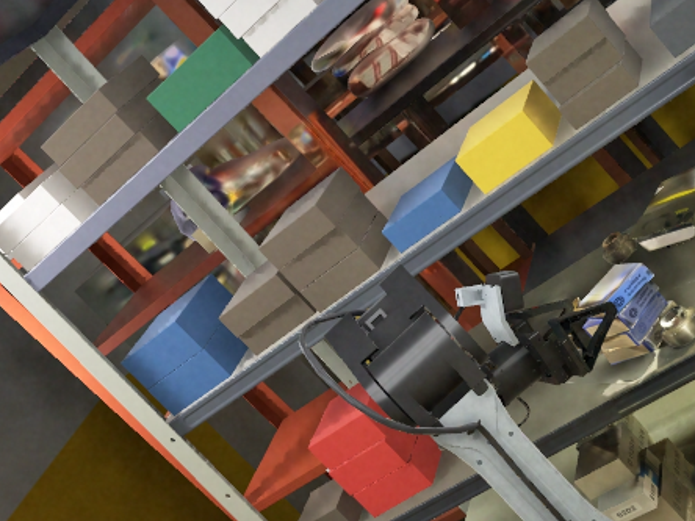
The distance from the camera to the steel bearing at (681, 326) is 1.200 meters.
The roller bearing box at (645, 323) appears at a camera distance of 1.247 meters.
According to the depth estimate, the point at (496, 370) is 1.200 meters from the camera.
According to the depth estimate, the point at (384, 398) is 0.875 meters from the camera.
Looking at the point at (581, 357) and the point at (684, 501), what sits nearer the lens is the point at (581, 357).
